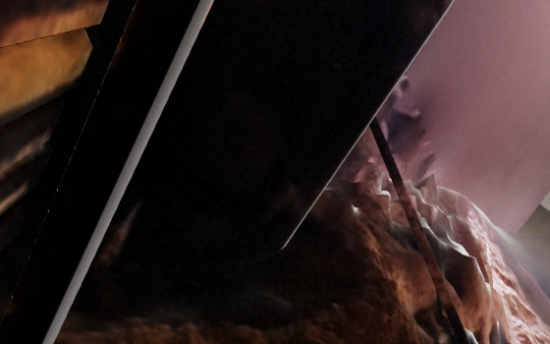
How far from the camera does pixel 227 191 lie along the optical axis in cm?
102.5

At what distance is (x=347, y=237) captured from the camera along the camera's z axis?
1356 mm

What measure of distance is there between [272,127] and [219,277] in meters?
0.401

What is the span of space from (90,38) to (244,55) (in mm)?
250

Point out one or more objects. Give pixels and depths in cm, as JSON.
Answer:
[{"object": "shovel", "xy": [448, 306], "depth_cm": 120.1}]

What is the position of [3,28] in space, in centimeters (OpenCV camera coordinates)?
(-11.5, -6.2, 21.3)

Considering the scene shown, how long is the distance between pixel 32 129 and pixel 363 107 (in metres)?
0.850

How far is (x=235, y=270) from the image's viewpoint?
3.865ft

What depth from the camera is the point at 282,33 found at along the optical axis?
2.816 feet

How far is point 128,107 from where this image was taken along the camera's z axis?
1.096 feet

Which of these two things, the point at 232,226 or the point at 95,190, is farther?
the point at 232,226

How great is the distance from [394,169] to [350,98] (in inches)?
15.01

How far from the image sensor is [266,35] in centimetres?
84.7

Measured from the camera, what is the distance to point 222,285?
43.64 inches

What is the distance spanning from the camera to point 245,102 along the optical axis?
0.904 m

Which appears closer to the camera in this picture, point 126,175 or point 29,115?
point 29,115

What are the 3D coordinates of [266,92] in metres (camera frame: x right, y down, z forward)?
(-0.013, -0.157, 0.913)

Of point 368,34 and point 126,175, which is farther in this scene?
point 368,34
